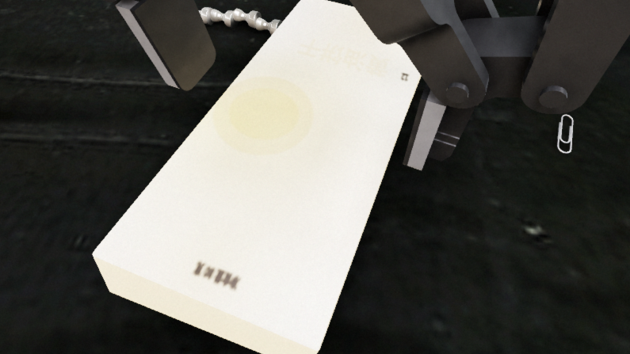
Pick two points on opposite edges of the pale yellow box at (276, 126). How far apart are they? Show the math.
True size ~ 14.7 cm
Edge pixels: (195, 326), (328, 0)
Size in the image = sqrt((328 - 195)**2 + (326 - 0)**2) = 352 px
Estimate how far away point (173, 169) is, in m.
0.118
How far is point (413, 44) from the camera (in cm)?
7.2
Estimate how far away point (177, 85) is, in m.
0.126
